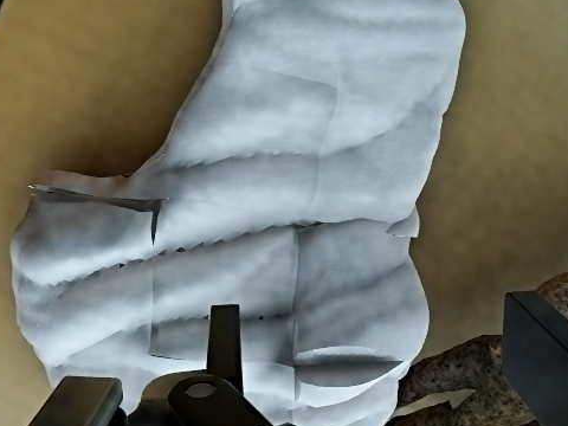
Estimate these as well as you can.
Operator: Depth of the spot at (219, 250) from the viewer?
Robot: 12.1 in
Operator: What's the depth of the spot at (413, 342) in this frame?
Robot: 11.8 in
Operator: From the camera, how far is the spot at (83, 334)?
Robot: 12.0 in
